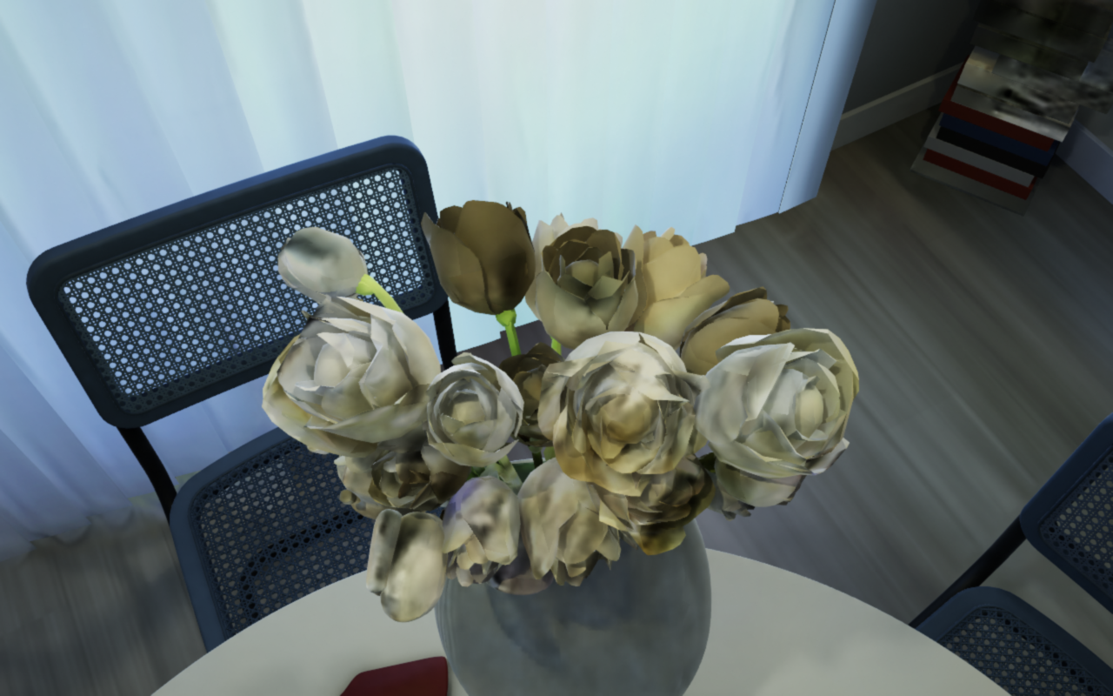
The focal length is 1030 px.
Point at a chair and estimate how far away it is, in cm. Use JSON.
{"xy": [426, 296], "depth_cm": 133.8}
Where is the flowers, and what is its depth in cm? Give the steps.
Location: (734, 391)
Edge pixels: (294, 438), (815, 328)
Apparent size = sqrt((815 - 294)^2 + (438 - 328)^2) = 532 px
Physical size: about 20.1 cm
Depth = focal length * physical size / apparent size = 1030 * 20.1 / 532 = 38.9 cm
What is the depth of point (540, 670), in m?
0.636
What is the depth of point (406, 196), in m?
1.229
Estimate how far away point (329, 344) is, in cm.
38.2
